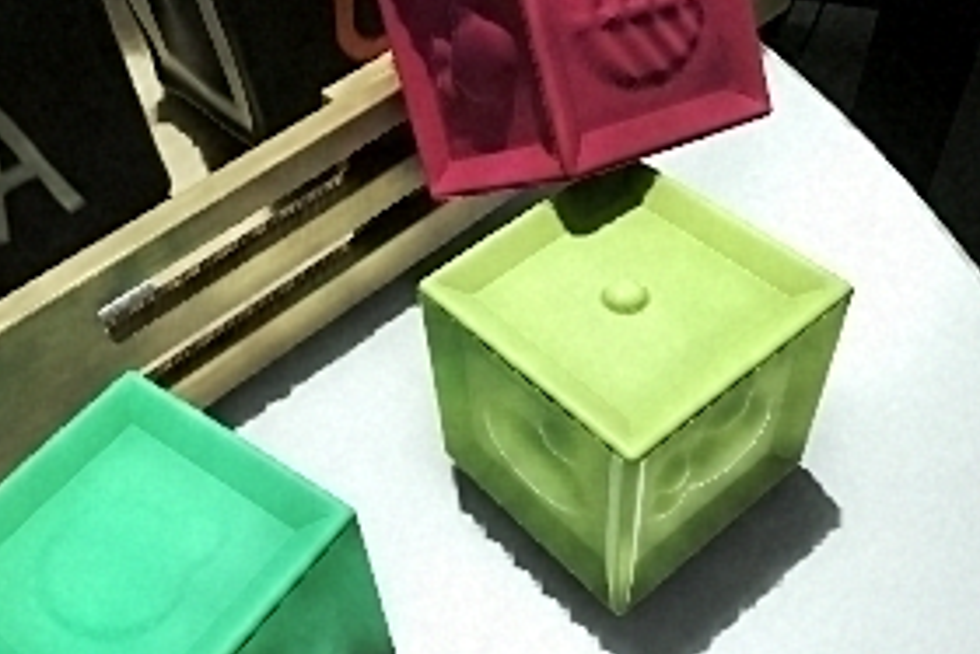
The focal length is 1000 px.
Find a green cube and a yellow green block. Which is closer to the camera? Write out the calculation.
Green cube: pixel (190, 631), depth ≈ 14.8 cm
Yellow green block: pixel (628, 295), depth ≈ 17.6 cm
Comparison: 14.8 < 17.6
Answer: green cube
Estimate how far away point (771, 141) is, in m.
0.276
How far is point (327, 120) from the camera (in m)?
0.222
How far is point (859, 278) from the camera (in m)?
0.240
